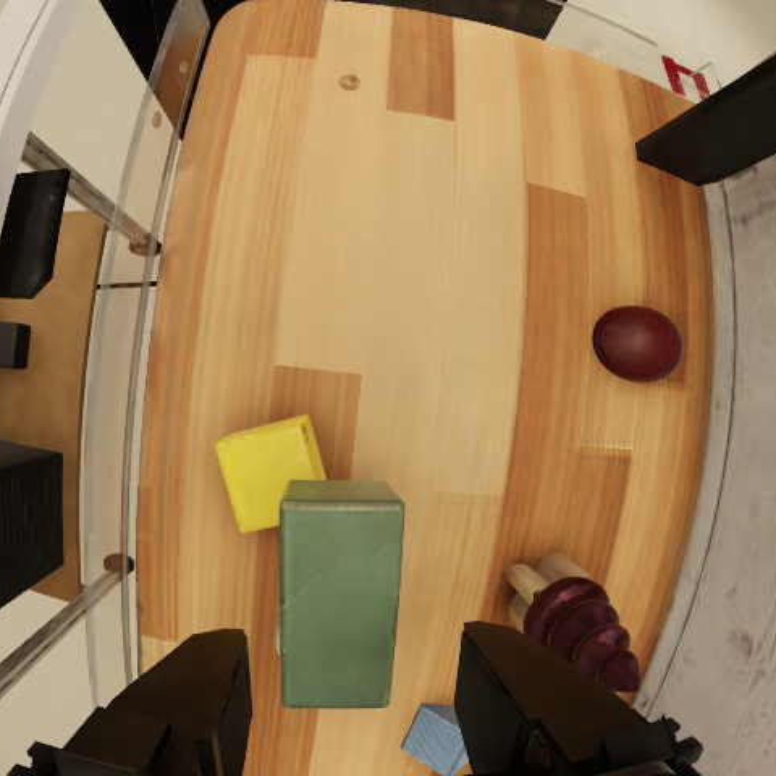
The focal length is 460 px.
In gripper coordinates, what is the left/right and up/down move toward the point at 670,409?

You'd move 0.146 metres right and 0.051 metres up.

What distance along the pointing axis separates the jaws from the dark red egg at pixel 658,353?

0.060 metres or so.

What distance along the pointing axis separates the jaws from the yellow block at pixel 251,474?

0.049 metres or so.

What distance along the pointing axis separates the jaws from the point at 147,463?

0.078 metres or so.

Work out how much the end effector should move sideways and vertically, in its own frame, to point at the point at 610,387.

Go 0.110 metres right and 0.061 metres up.

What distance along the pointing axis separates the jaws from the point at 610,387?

0.076 metres or so.

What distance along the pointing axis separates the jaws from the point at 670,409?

0.076 metres or so.

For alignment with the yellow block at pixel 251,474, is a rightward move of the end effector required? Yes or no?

No.

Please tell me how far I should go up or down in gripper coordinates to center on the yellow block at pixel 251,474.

Go 0.034 metres up.

